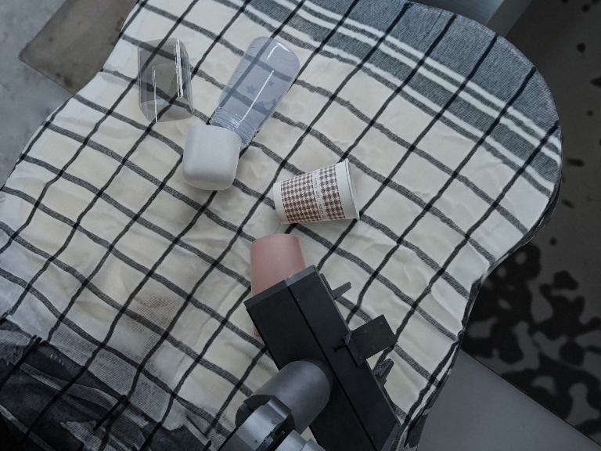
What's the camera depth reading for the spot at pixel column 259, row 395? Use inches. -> 19.9 inches.
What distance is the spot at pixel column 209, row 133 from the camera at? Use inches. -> 35.1 inches.
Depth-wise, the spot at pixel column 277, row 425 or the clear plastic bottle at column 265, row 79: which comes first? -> The spot at pixel column 277, row 425.
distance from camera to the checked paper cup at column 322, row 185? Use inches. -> 34.1 inches.
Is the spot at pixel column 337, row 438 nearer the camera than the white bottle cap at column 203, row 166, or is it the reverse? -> The spot at pixel column 337, row 438.
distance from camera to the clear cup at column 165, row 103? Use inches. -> 38.6 inches.
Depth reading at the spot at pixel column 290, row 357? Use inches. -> 23.8 inches.
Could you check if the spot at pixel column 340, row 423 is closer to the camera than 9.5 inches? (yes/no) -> No.
